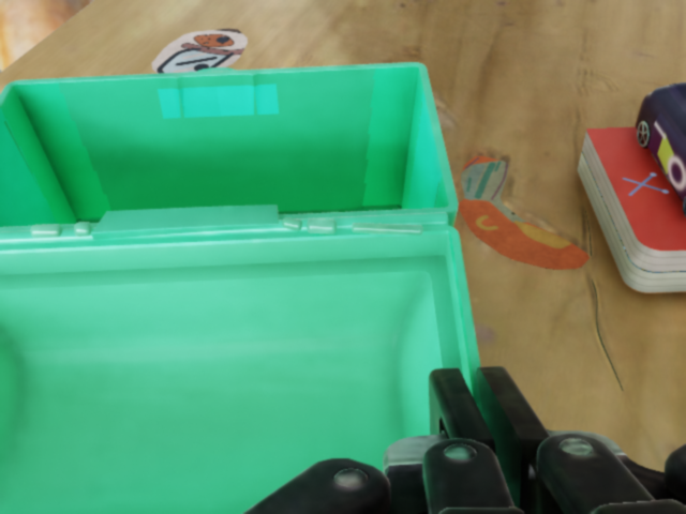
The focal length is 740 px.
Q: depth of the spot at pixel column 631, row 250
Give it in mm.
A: 244 millimeters
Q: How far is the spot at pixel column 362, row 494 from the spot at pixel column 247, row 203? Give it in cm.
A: 18.4 centimeters
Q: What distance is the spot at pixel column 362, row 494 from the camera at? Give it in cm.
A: 10.7 centimeters
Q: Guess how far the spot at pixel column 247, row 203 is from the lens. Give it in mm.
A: 278 millimeters
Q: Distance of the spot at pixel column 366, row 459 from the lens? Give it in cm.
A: 19.3 centimeters
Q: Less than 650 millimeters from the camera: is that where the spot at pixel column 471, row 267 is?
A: yes
